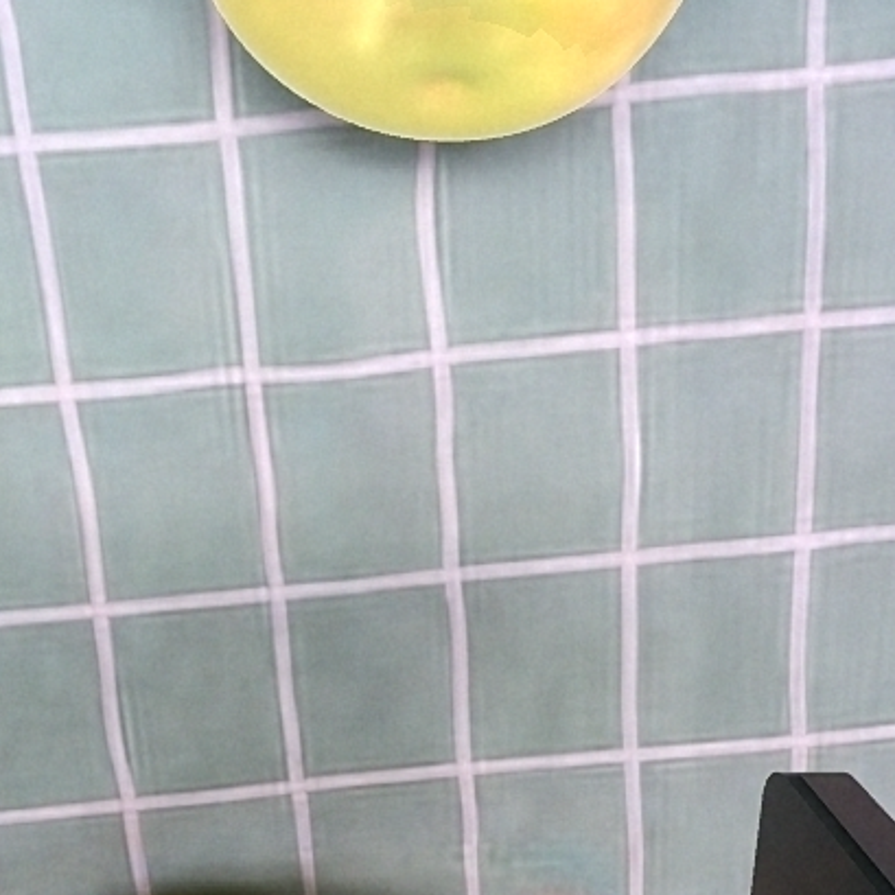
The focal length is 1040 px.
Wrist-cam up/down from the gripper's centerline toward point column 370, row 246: Up.
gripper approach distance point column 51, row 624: 109 mm.
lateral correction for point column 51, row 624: Left.
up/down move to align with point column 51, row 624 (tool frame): Down by 19 mm.
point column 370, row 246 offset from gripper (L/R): Right by 4 mm.
